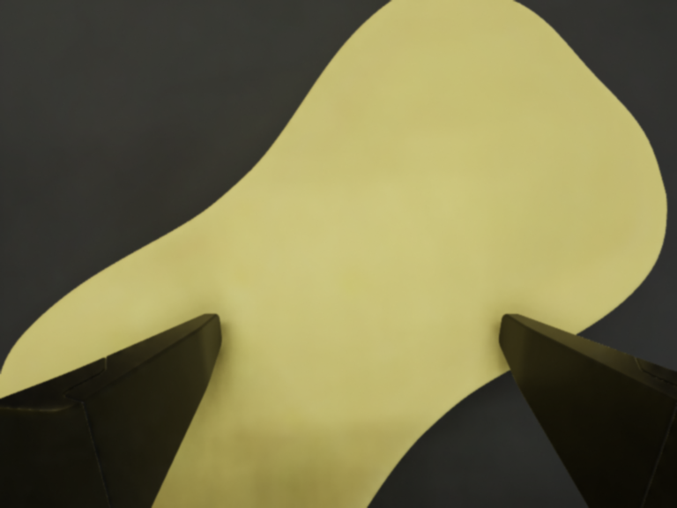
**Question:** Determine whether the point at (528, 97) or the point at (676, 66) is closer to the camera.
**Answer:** the point at (528, 97)

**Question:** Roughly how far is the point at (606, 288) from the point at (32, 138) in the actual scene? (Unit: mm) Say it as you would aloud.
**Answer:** two hundred fifty-eight millimetres

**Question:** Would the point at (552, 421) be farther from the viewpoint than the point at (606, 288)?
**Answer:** no

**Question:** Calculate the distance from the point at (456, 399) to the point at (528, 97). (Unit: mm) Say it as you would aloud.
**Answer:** ninety-nine millimetres

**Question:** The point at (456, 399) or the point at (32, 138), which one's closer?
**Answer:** the point at (456, 399)

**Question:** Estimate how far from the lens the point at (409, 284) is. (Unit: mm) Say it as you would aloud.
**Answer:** one hundred twelve millimetres

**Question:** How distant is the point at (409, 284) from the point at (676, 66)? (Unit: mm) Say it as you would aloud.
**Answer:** one hundred ninety-four millimetres

